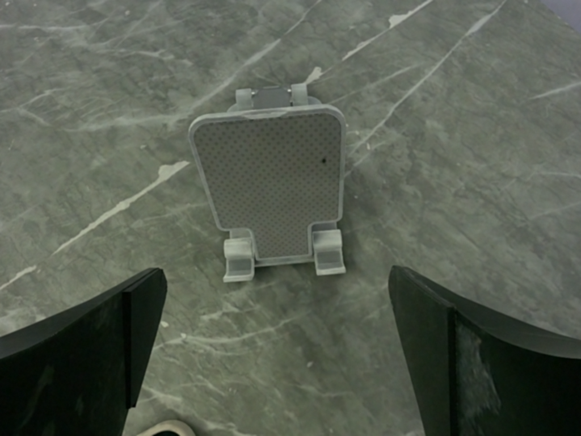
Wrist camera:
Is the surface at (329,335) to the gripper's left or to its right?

Right

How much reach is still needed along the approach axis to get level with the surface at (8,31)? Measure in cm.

21.9 centimeters

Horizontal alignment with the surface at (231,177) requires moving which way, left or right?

Left

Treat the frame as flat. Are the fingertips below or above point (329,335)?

Above

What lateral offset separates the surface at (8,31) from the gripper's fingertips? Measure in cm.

Left 20.8 centimeters

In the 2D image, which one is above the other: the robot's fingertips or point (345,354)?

The robot's fingertips

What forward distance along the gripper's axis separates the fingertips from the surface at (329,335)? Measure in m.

0.011 meters

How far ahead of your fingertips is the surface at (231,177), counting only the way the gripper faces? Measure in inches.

1.8 inches

